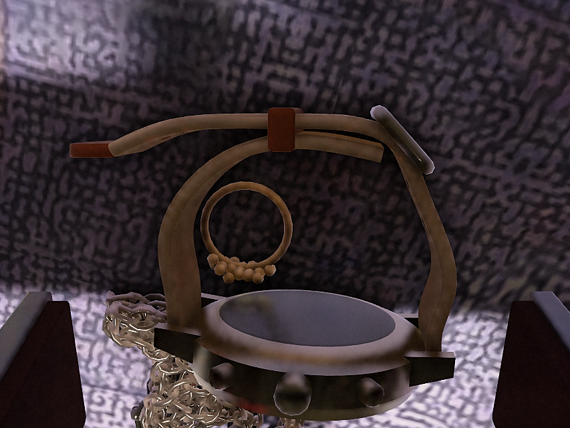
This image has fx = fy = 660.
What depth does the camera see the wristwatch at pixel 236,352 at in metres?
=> The range from the camera to the wristwatch at pixel 236,352 is 0.107 m.
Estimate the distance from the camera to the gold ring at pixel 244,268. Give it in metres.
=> The distance from the camera to the gold ring at pixel 244,268 is 0.138 m.
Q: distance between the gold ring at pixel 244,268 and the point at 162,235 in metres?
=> The real-world distance between the gold ring at pixel 244,268 and the point at 162,235 is approximately 0.027 m.
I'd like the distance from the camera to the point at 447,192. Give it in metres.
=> The point at 447,192 is at a depth of 0.131 m.
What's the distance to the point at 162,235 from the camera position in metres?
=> The estimated depth of the point at 162,235 from the camera is 0.115 m.
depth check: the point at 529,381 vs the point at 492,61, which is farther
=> Given the point at 529,381 and the point at 492,61, the farther one from the lens is the point at 492,61.
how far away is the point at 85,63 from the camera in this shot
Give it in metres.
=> The camera is separated from the point at 85,63 by 0.127 m.
